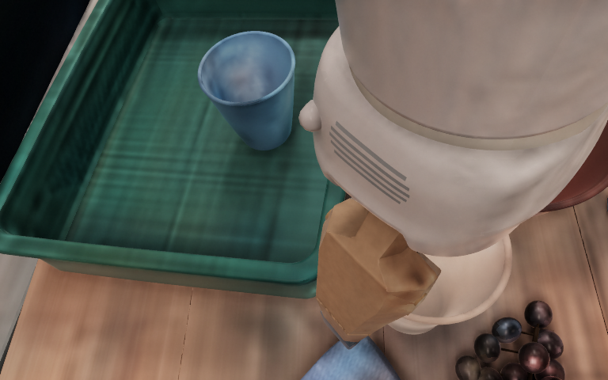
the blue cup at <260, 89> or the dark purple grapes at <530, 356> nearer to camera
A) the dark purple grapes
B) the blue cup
A)
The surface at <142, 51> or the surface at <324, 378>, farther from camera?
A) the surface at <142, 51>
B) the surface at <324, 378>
A)
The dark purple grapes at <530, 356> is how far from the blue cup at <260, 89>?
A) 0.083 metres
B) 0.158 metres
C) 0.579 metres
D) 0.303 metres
D)
